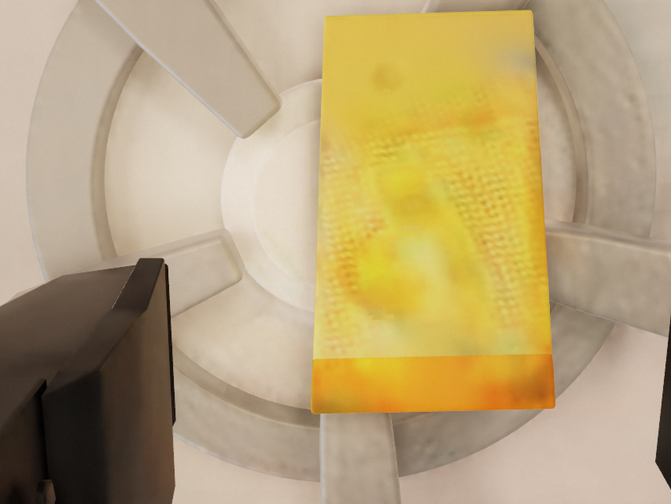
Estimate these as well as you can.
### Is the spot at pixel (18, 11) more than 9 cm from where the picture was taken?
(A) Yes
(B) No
A

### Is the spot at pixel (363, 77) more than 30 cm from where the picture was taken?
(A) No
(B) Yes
A

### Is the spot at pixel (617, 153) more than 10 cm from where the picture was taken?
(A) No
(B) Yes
B

